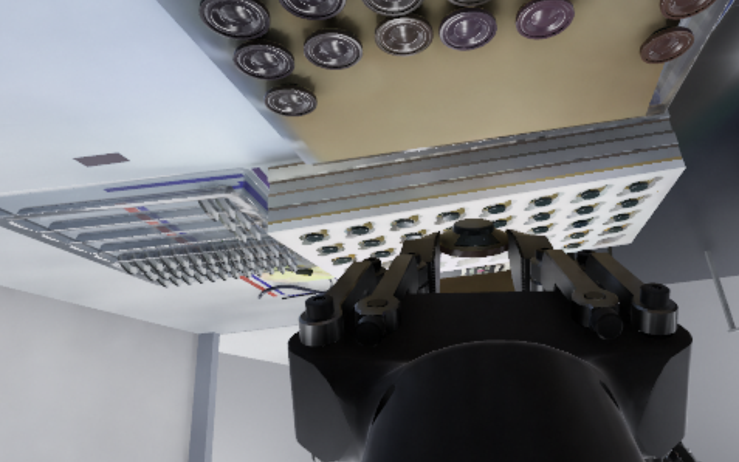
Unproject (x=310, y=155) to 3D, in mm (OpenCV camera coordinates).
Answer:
(-47, -64, 429)

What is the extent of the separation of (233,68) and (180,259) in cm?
45.6

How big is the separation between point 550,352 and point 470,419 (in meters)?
0.02

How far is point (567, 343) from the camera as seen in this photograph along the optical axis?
0.11 metres

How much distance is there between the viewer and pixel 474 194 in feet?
1.51

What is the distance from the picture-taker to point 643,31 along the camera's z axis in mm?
283

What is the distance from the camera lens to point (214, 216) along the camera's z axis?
0.56 metres

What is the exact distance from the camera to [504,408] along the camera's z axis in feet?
0.23

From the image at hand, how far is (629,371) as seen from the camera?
9.9cm

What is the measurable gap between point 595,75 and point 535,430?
1.065 ft

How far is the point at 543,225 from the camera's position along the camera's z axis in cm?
54.7

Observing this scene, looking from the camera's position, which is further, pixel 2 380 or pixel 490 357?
pixel 2 380

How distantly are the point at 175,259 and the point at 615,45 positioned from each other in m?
0.60

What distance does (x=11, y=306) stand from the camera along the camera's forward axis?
89.2 cm

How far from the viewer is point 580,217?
52.6 centimetres

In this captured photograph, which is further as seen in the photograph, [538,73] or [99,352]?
[99,352]

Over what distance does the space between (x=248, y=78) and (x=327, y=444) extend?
26.1 cm

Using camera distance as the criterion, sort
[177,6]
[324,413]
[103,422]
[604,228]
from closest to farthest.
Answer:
[324,413], [177,6], [604,228], [103,422]

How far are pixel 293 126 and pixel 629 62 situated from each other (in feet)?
0.81

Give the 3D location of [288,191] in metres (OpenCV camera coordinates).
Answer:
(-0.076, -0.041, 0.513)

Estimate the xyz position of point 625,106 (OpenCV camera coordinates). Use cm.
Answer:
(20.5, -9.9, 36.7)

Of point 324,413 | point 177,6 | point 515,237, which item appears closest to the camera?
point 324,413

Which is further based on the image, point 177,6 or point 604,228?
point 604,228
